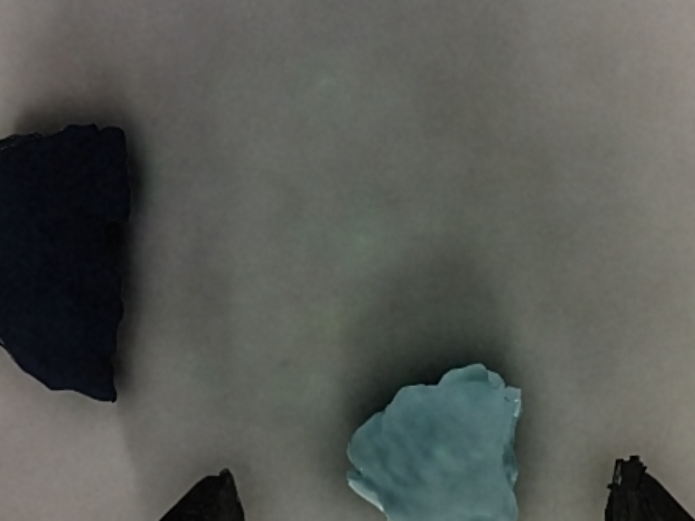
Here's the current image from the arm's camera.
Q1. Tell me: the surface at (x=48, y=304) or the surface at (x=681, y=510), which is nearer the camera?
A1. the surface at (x=681, y=510)

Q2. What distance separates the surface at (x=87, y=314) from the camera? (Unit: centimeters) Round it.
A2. 11 cm

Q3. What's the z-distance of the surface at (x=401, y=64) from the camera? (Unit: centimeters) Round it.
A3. 10 cm

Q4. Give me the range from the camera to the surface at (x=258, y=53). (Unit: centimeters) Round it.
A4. 10 cm

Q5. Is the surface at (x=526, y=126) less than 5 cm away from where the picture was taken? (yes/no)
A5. no

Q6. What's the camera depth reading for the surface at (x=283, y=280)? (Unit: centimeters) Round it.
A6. 11 cm

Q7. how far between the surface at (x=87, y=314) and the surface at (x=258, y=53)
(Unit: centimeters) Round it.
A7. 6 cm

